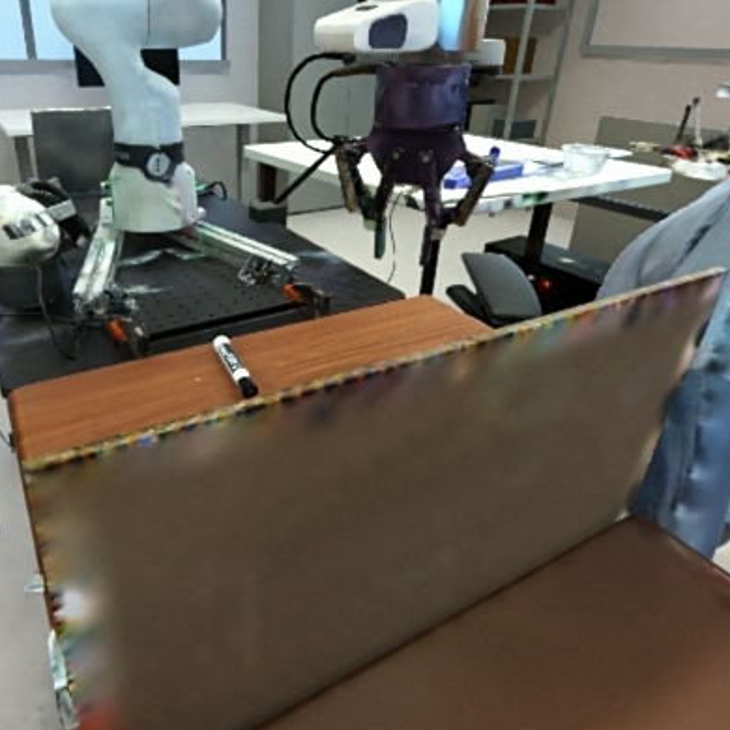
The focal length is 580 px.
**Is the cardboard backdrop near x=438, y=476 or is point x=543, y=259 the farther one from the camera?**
point x=543, y=259

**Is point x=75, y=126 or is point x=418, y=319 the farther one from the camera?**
point x=75, y=126

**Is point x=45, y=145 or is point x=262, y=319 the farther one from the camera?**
point x=45, y=145

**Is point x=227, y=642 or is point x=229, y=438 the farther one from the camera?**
point x=227, y=642

